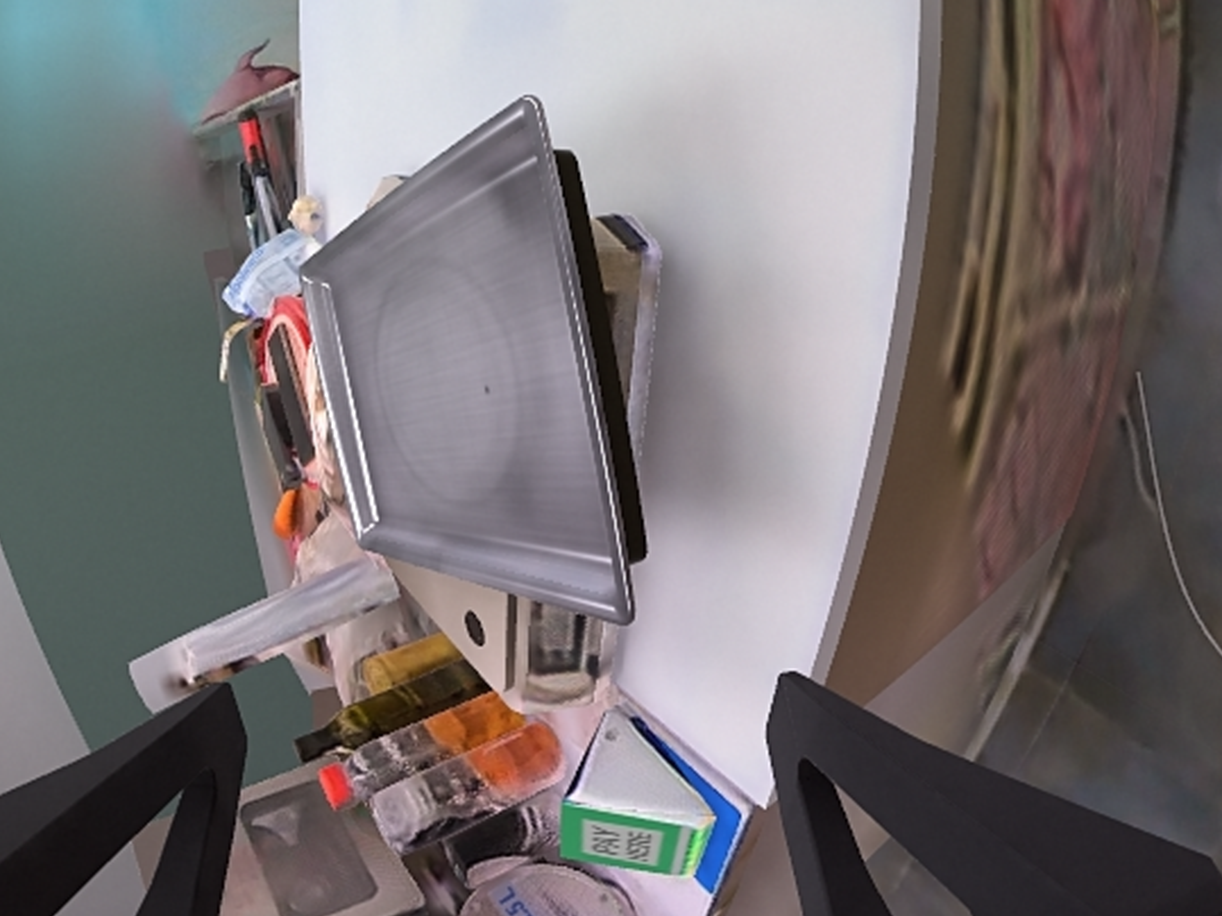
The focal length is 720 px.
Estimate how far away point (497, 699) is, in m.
0.71
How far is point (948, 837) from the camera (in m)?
0.06
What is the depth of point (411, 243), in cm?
42.0
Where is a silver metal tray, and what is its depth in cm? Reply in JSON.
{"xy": [429, 463], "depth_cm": 48.3}
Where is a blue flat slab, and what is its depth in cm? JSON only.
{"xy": [719, 837], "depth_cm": 48.2}
